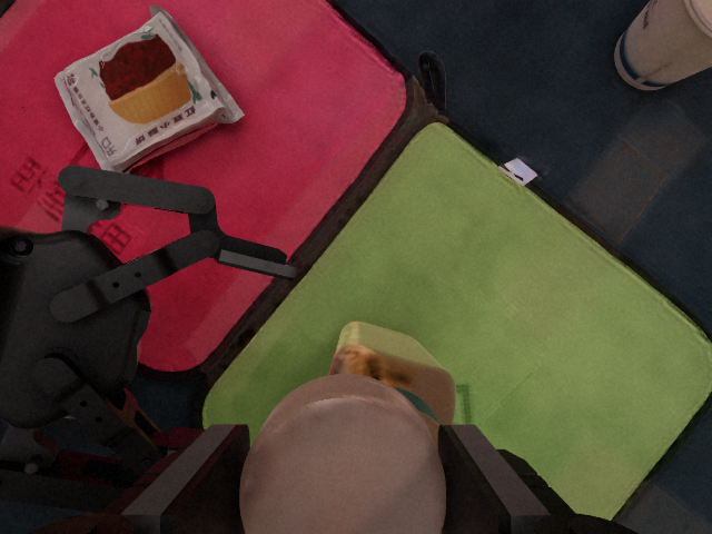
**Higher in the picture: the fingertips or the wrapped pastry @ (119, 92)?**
the wrapped pastry @ (119, 92)

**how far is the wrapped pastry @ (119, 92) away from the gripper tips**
312 millimetres

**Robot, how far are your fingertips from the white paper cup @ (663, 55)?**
334 millimetres

